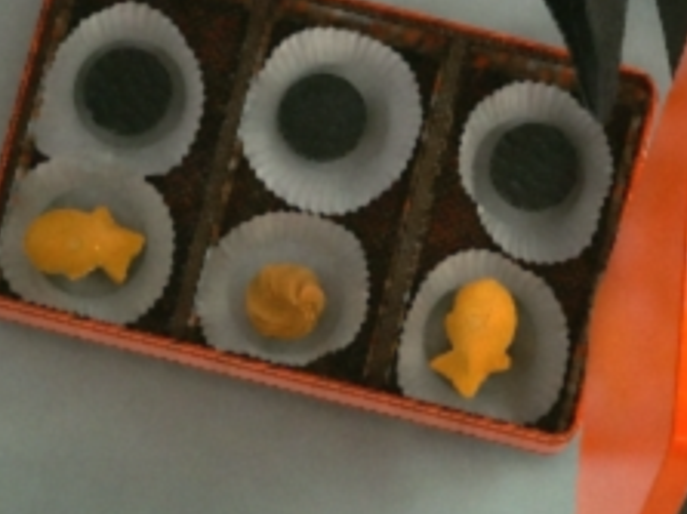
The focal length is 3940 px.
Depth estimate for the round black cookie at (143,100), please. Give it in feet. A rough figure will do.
approx. 7 feet
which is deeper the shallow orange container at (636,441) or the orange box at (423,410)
the orange box
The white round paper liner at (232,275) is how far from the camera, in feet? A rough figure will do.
approx. 7 feet
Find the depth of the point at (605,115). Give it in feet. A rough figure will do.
approx. 6 feet
